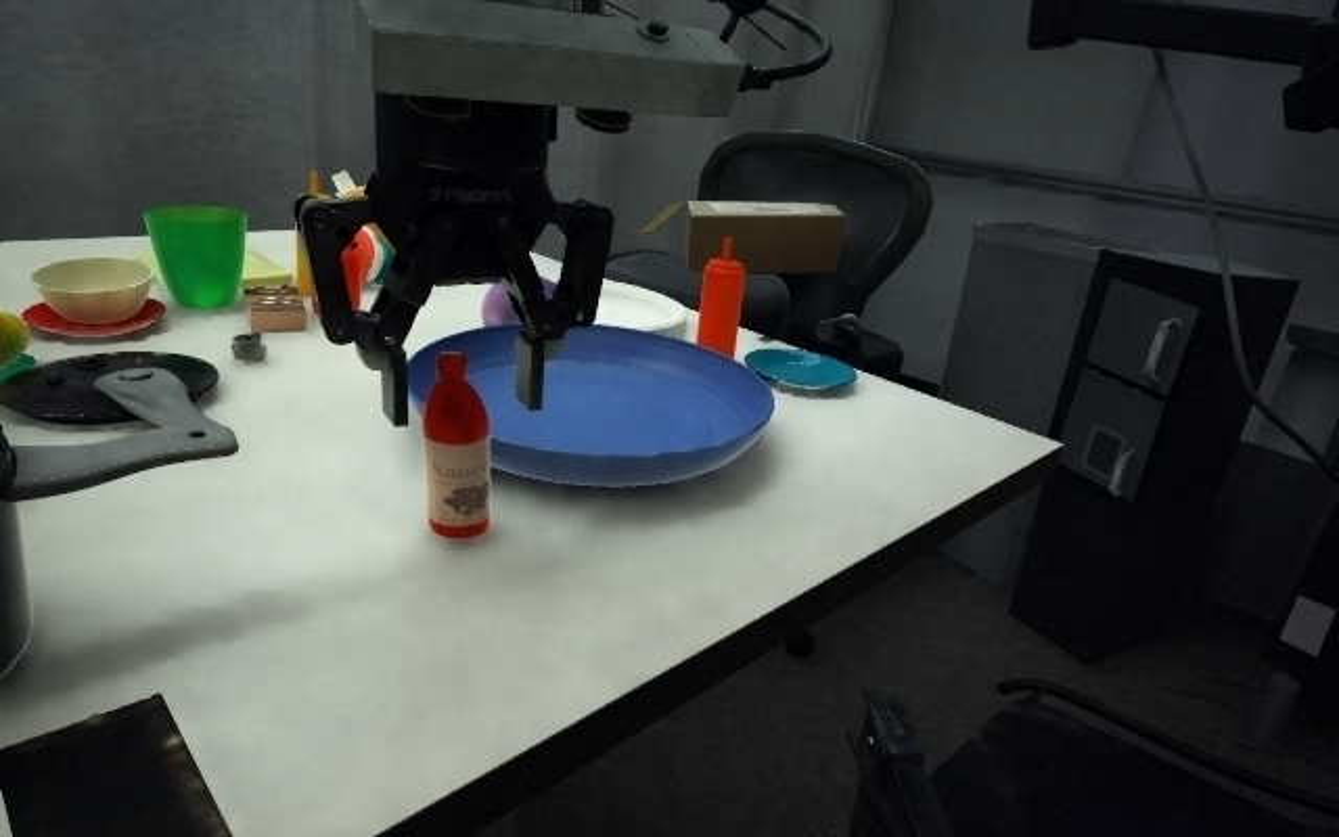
### Estimate how far from the lens the red squeeze bottle seen at (720, 321) is. Use cm. Round it. Answer in a sentence.
That's 70 centimetres.

### How far apart, point to point, are the red sauce bottle seen at (463, 478) and the red squeeze bottle seen at (720, 321)? Use cm. Round it. Answer in a sentence.
It's about 34 centimetres.

### Looking at the red sauce bottle seen at (463, 478), how wide is it? Use cm. Round it. Tell me briefly.
3 centimetres, roughly.

